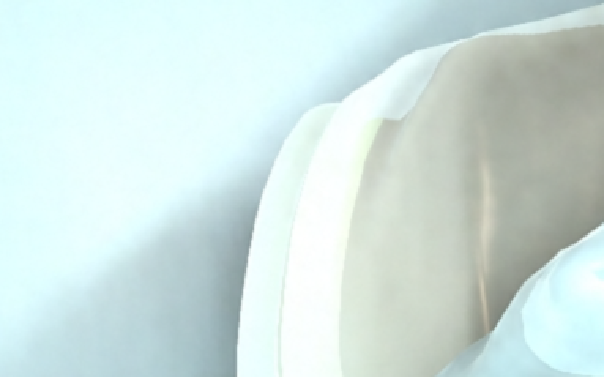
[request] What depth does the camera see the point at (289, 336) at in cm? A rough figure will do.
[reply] Its depth is about 50 centimeters.
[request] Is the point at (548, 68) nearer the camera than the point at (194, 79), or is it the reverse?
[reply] I'd say the point at (548, 68).
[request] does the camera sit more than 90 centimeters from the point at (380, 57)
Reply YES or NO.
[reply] NO.
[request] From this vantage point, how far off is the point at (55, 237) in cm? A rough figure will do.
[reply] About 59 centimeters.
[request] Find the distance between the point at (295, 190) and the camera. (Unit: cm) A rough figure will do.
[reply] Estimated at 52 centimeters.
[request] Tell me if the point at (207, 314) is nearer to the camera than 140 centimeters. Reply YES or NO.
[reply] YES.
